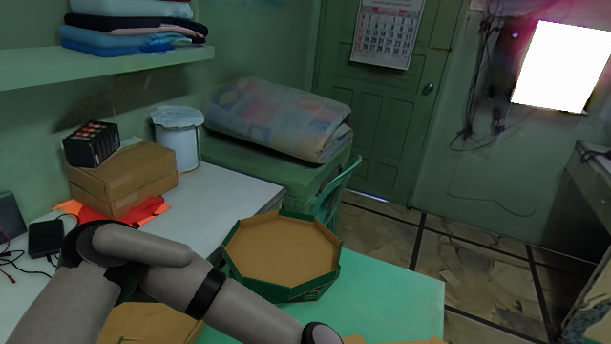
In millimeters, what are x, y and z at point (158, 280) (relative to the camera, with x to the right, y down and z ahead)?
(-173, 127, 401)

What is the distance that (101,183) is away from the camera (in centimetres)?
103.1

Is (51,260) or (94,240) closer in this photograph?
(94,240)

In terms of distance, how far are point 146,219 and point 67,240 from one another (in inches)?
30.83

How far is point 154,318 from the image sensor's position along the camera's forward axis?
0.782m

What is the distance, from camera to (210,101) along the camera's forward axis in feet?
5.177

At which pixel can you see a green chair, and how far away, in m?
[320, 211], 1.814 m

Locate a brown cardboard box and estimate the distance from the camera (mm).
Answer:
(94, 203), 1094 mm

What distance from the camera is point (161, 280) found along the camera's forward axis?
40.1 centimetres

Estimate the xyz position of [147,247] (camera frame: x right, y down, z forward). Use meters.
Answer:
(-0.178, 0.085, 0.386)

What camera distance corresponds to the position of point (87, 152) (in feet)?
3.355

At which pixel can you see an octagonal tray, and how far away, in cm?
(257, 262), 94.5 cm

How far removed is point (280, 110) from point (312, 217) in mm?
569

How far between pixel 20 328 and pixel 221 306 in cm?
18.6

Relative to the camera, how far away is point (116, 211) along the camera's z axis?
106.5cm

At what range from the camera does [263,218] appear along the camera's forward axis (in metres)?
1.100

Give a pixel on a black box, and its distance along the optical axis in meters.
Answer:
(76, 151), 1.026 meters

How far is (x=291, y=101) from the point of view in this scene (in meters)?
1.587

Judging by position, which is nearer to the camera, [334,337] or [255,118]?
[334,337]

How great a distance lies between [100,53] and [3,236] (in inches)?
22.32

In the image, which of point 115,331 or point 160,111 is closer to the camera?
point 115,331
